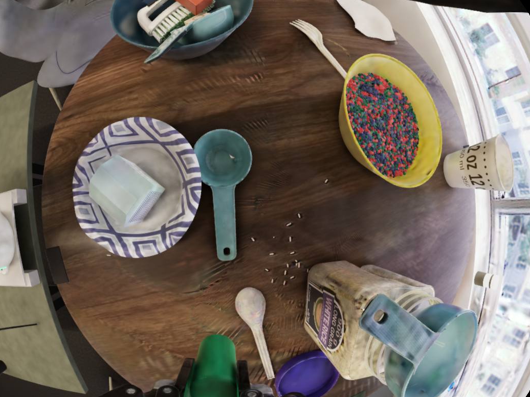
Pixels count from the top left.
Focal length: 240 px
Q: In order to align with the yellow bowl at <426, 145>, should the arm translate left or right? Answer in JSON.
A: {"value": "right"}
Q: You're looking through the wrist camera. How would you move to aim straight at the teal measuring cup at <188, 32>? Answer in millimetres. Answer in JSON. Use signs: + is right and up.
A: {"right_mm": -39, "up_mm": 312}
Q: Find the offset of the light spoon at <250, 306> from the fingertip point, expressed in the gripper frame. Answer in millimetres. Answer in JSON. Count right and up and forward as positive.
A: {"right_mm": 31, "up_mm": 7, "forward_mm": 134}
Q: Quick check: fingertips to the teal scoop at <217, 163>, along the approach axis, how far? Answer in millimetres. Answer in JSON.
A: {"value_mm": 118}
Q: Tool tip moves 50 mm along its heading. Still short of the yellow bowl at <426, 145> afterwards? Answer in JSON.
A: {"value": true}
Q: need the TCP aimed at the teal scoop at <217, 163>, camera frame up or down? Answer in JSON.
A: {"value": "up"}
Q: How far forward, along the gripper's axis, is the teal measuring cup at <188, 32> from the tips of the jaws? Answer in millimetres. Answer in JSON.
A: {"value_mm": 43}
